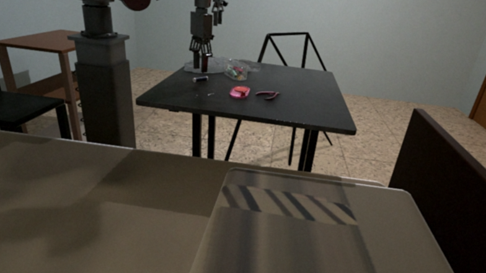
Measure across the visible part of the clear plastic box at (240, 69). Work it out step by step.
True size ≈ 15.1 cm
Edge pixels: (224, 69), (259, 69)
Size in the image = 259 - 224 = 35 px
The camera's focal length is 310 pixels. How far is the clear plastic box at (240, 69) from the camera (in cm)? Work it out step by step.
Distance from the camera = focal length * true size / size in the image = 310 * 15.1 / 35 = 133.7 cm
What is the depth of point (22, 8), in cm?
220.2
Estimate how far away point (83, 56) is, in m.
1.22
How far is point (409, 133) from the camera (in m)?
1.04
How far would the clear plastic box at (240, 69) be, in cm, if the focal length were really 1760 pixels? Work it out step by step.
Distance from the camera = focal length * true size / size in the image = 1760 * 15.1 / 35 = 759.3 cm
